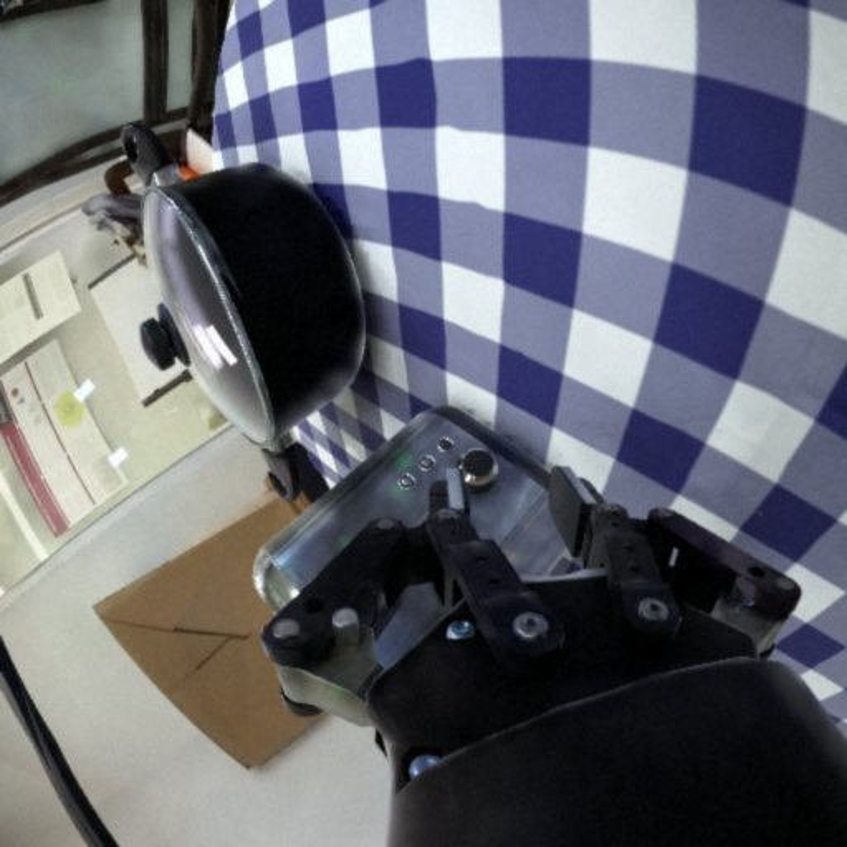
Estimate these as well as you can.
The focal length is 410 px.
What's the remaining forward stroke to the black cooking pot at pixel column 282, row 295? The black cooking pot at pixel column 282, row 295: 96 mm.
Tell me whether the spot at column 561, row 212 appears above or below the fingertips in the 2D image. The spot at column 561, row 212 appears above the fingertips in the 2D image.
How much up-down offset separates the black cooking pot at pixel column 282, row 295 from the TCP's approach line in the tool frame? Around 81 mm up, I think.
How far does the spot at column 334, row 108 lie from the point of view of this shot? It's 214 mm away.
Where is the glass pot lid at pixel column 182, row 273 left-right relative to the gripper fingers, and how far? 192 mm left, approximately.
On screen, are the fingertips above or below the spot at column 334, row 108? In the picture, the fingertips are below the spot at column 334, row 108.
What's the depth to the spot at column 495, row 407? It's about 274 mm away.
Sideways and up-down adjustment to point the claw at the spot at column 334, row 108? 96 mm left and 212 mm up should do it.
